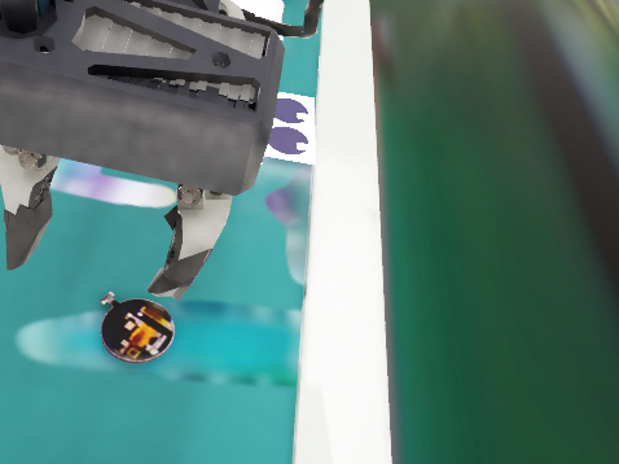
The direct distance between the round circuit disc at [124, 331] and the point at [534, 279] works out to 32 cm.
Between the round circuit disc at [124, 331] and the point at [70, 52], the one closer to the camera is the point at [70, 52].
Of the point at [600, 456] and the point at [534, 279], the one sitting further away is the point at [534, 279].
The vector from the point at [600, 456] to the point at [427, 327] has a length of 13 cm.
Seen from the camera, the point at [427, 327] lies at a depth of 44 cm.
